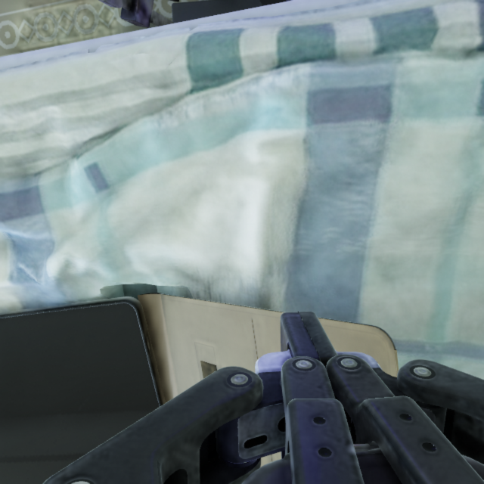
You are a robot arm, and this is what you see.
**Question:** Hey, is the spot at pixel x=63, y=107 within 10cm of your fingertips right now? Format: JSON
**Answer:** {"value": false}

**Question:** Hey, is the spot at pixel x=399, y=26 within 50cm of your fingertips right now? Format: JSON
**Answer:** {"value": true}

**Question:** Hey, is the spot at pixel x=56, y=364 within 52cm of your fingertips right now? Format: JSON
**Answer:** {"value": true}

